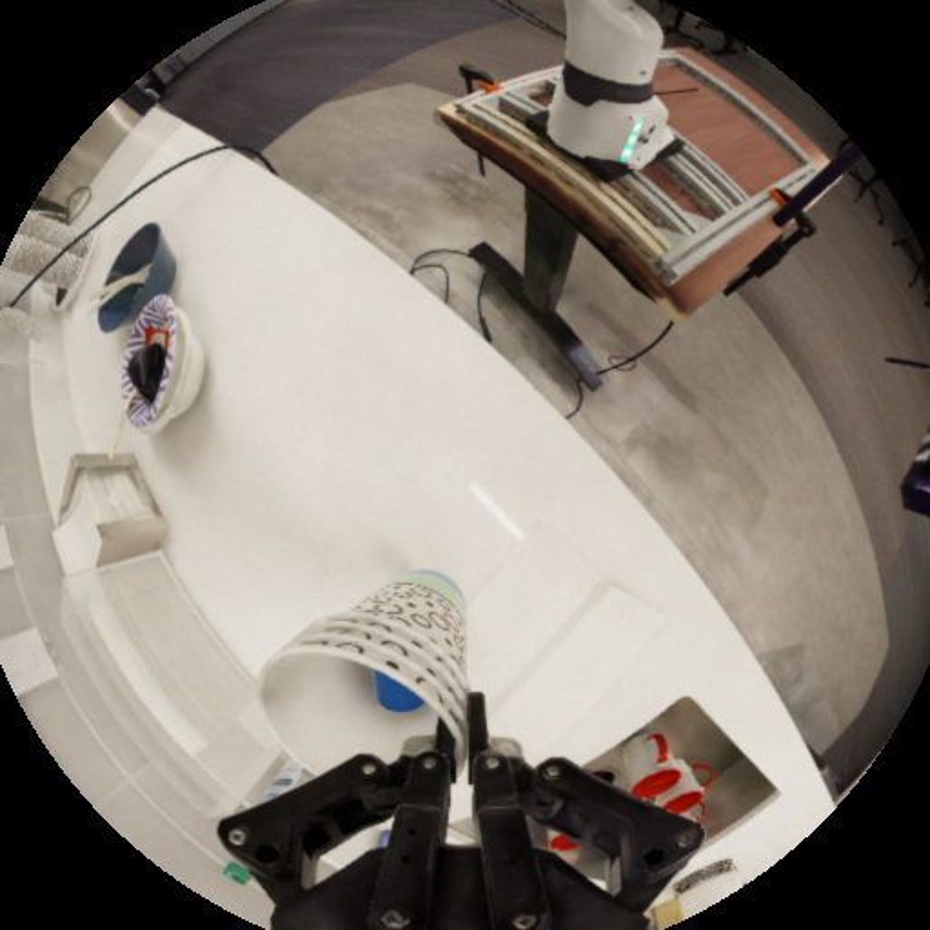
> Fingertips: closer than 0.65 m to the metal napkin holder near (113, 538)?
yes
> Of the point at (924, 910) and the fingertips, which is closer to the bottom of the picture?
the point at (924, 910)
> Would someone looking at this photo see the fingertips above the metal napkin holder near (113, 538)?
no
